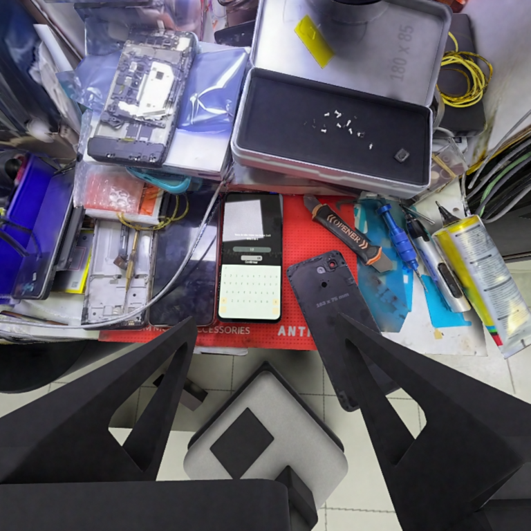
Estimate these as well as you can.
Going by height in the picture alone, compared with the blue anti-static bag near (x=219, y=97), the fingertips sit lower.
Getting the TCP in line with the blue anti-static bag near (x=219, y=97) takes 4.4 cm left and 15.5 cm up.
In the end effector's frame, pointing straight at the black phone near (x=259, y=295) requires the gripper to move down.
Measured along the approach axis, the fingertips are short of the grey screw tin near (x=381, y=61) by 18.1 cm.
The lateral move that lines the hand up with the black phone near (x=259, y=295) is 0.6 cm left.
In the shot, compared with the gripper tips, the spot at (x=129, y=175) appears higher.
